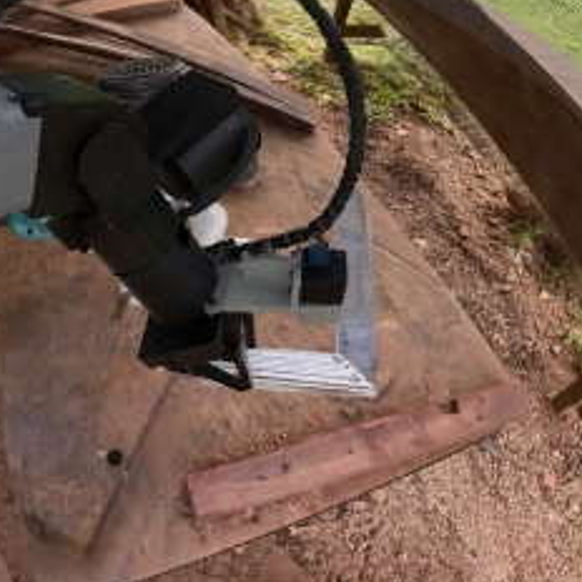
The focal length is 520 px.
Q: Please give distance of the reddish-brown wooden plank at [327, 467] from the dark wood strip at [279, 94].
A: Looks like 23.4 inches.
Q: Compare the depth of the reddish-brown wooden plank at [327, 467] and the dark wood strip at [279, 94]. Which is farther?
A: The dark wood strip is further.
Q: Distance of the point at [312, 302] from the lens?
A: About 13.4 inches.
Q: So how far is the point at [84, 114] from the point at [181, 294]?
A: ~5.7 inches
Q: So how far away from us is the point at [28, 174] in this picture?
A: The depth is 8.0 inches.
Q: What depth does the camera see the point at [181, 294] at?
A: About 12.9 inches.
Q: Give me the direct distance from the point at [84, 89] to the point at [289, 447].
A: 13.0 inches or so.
